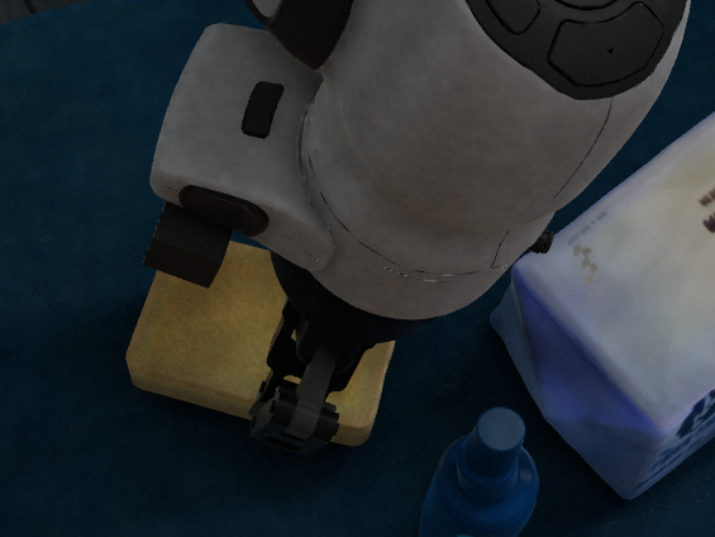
Prompt: depth from camera for pixel (547, 359)
Response: The depth is 0.735 metres.

Prompt: At what distance from the camera does pixel (403, 46) appear?
Response: Looks like 0.486 metres.

Prompt: What is the depth value of pixel (465, 227)?
Response: I'd estimate 0.537 metres.

Prompt: camera to pixel (504, 193) distance pls
Response: That's 0.509 metres.

Prompt: Give the 3D distance separating pixel (504, 193) and pixel (403, 46).
Response: Somewhere around 0.054 metres.

Prompt: In this picture, how far from the camera is pixel (399, 512)?
Response: Maybe 0.777 metres.

